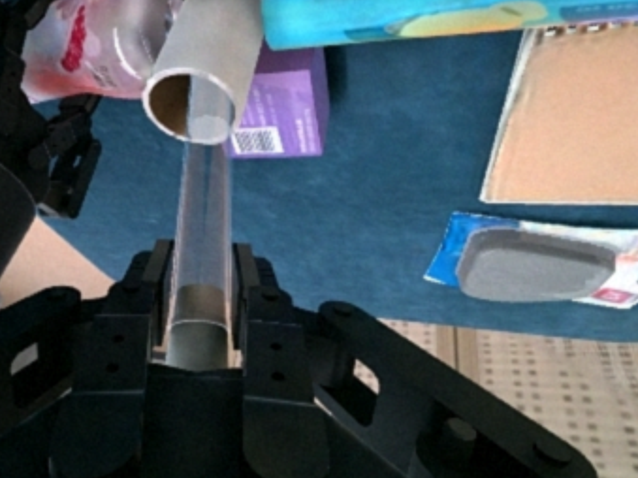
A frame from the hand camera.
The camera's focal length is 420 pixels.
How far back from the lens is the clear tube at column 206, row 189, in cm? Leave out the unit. 14.8
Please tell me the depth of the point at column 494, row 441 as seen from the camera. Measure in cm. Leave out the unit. 8.4
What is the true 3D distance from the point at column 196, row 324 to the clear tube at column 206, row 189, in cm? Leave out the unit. 5.0
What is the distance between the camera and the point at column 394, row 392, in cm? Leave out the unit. 9.8
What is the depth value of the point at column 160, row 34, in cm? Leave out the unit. 20.2
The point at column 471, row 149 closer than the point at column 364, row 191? Yes
